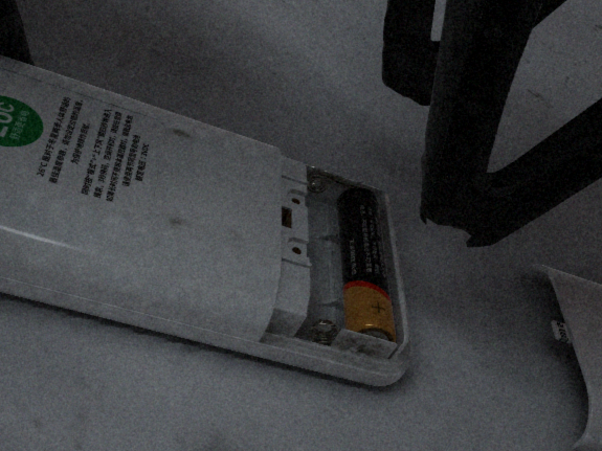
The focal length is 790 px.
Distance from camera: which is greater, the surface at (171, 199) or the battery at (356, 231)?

battery at (356, 231)

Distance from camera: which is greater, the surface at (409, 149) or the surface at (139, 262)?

surface at (409, 149)

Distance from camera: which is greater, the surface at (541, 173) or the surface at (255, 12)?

surface at (255, 12)

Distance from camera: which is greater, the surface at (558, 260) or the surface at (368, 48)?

surface at (368, 48)

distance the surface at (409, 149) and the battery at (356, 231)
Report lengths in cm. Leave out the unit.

7.3

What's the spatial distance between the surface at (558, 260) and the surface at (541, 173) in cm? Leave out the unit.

10.7

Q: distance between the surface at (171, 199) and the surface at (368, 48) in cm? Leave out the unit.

14.7

